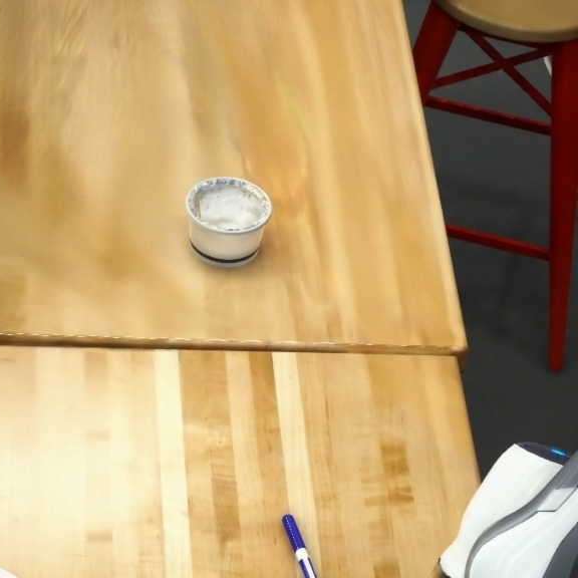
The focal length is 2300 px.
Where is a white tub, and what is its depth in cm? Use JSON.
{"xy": [228, 213], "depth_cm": 267.6}
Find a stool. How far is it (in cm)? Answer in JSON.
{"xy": [537, 25], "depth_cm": 357.8}
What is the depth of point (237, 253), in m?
2.615
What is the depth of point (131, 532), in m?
2.323
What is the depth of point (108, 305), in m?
2.569
